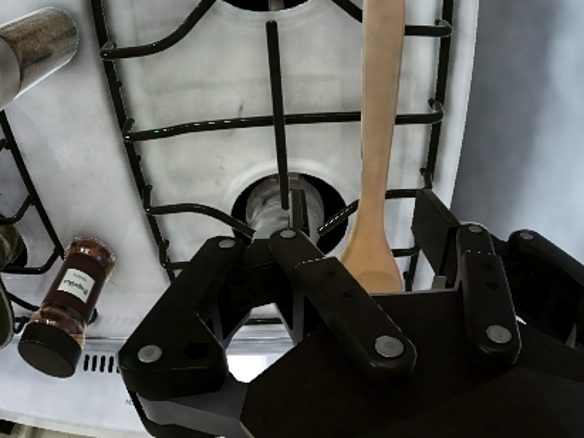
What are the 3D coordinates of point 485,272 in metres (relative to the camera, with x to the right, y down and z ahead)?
(0.051, 0.014, 0.096)

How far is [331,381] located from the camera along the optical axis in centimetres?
7.5

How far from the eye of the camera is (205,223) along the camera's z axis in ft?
1.156

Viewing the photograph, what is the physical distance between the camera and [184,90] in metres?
0.277

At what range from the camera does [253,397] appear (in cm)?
7.3

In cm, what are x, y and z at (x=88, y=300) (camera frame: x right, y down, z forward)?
(-16.5, 6.6, 29.2)

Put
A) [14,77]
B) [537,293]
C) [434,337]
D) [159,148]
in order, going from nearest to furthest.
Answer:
[434,337]
[537,293]
[14,77]
[159,148]

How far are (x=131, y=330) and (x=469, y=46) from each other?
1.383 ft

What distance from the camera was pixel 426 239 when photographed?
0.156 metres

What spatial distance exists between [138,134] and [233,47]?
0.088 meters

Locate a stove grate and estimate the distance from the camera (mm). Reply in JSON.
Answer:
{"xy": [127, 135], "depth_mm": 245}

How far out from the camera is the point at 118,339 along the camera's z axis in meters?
0.416

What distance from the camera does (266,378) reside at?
0.077 meters

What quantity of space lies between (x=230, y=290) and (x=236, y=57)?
19.9 cm

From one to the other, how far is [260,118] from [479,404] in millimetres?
225

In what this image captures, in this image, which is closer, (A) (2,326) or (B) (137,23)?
(B) (137,23)

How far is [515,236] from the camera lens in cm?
12.1

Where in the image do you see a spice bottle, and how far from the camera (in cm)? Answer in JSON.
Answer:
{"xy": [51, 27], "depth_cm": 19.1}

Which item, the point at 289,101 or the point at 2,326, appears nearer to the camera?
the point at 289,101

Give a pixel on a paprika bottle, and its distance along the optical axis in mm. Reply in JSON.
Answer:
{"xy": [90, 263], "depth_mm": 311}

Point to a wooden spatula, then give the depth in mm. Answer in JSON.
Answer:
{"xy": [382, 53], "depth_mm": 205}
